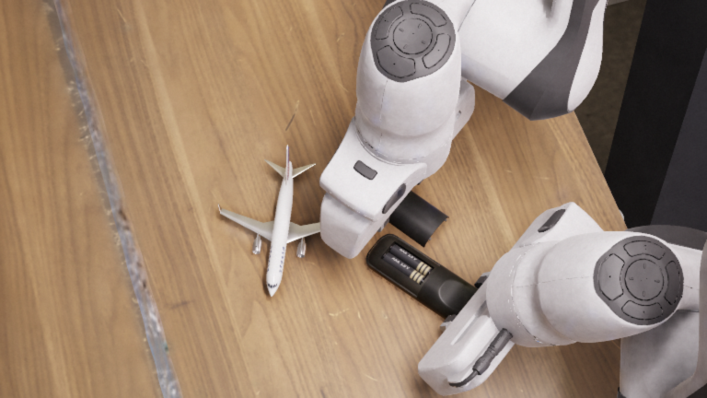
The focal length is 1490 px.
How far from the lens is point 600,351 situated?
139.0cm

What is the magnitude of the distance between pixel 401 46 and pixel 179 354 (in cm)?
39.4

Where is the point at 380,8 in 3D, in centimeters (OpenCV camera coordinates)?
(2.9, -20.2, 158.2)

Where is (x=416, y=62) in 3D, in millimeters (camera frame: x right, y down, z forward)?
(50, -109, 1191)

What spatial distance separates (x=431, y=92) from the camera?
1205mm

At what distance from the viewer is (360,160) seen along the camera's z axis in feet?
4.302

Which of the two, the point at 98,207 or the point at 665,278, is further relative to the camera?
the point at 98,207

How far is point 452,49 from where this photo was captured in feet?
3.922

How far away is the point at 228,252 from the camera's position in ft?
4.758

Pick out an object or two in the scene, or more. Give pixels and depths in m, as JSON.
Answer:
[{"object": "battery", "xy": [404, 259], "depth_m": 1.422}, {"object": "toy airplane", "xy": [288, 230], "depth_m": 1.445}, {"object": "black remote", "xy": [452, 293], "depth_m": 1.402}]

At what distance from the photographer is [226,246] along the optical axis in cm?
145.4

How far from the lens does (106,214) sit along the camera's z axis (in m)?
1.474

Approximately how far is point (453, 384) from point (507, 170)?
293mm

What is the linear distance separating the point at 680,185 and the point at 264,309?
32.69 inches

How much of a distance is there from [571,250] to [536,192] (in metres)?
0.304

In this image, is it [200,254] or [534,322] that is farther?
[200,254]

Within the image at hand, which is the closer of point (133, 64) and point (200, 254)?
point (200, 254)

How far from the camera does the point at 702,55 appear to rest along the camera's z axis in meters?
1.751
